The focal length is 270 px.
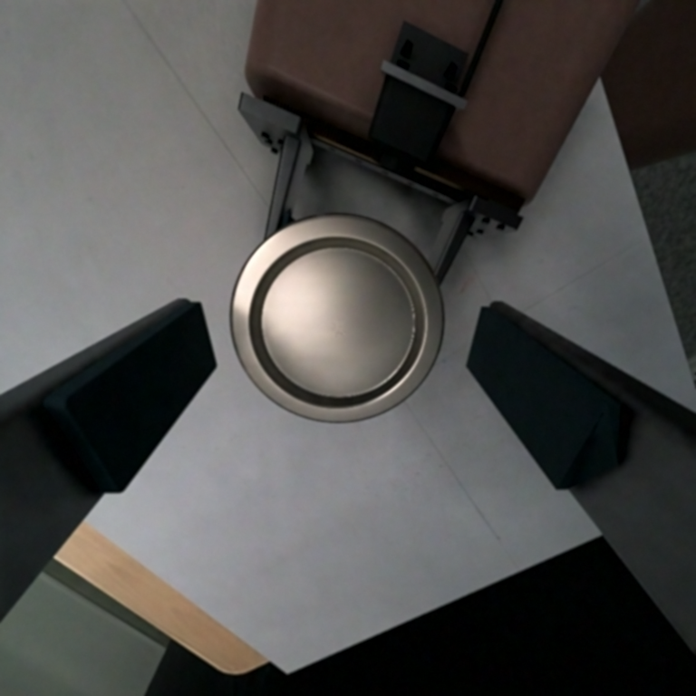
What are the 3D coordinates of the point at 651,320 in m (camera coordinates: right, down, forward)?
(0.224, -0.020, 0.201)

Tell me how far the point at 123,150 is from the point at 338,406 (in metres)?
0.201

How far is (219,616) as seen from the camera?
0.970 ft

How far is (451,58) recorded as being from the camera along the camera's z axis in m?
0.103

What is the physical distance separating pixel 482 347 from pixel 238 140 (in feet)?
0.596

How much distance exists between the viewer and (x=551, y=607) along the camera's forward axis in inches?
29.04

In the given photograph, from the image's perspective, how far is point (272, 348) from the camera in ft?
0.309

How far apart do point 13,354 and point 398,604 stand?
41.6 cm

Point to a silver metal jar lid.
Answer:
(337, 357)

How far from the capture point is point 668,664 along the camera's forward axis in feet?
1.869

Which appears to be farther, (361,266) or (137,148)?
(137,148)

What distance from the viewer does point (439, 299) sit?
8.7 cm

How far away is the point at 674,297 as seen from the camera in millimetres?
806

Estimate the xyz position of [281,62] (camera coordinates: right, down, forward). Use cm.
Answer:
(-2.6, -11.0, 10.5)

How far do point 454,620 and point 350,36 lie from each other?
4.004 ft

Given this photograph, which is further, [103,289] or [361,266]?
[103,289]

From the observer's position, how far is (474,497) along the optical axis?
0.823ft
